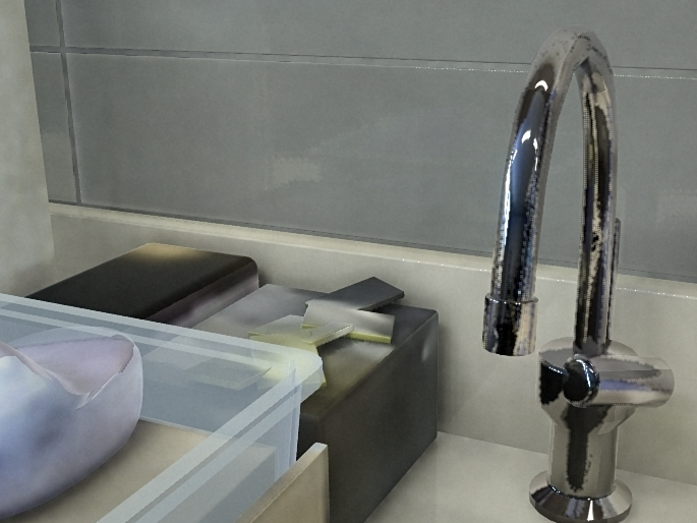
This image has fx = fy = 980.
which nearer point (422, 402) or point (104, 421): point (104, 421)
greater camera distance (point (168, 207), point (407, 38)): point (168, 207)
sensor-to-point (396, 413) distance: 48.5 cm
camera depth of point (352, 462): 44.4 cm
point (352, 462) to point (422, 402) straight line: 8.3 cm
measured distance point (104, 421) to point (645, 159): 28.2 cm
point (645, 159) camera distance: 47.9 cm
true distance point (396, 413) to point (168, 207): 22.2 cm
